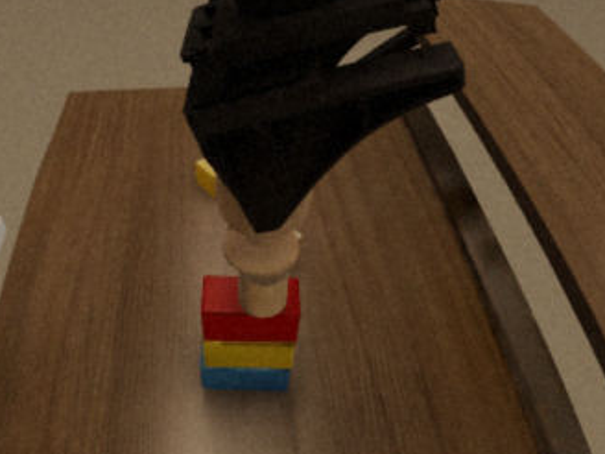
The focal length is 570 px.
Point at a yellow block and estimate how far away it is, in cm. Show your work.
Position in the image: (266, 351)
Opposite edges: (203, 353), (292, 355)
Size in pixels = √((292 - 203)² + (355 - 353)²) = 89 px
True size ≈ 5.9 cm
Depth = focal length × true size / size in pixels = 570 × 5.9 / 89 = 37.8 cm
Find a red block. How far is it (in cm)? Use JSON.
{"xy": [224, 296], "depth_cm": 34.5}
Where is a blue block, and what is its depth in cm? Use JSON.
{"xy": [275, 379], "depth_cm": 38.3}
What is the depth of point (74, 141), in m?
0.60
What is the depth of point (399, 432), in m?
0.37
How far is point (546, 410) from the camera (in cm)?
38.3
